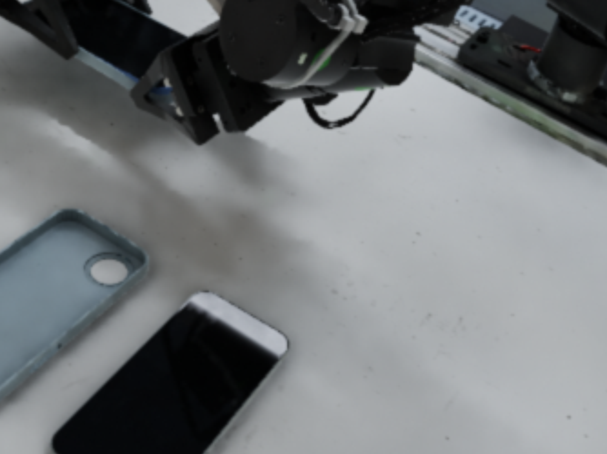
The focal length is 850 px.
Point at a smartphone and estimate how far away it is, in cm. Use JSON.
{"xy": [168, 427], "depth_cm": 47.1}
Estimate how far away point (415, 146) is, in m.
0.716
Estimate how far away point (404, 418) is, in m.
0.522
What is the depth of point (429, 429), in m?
0.520
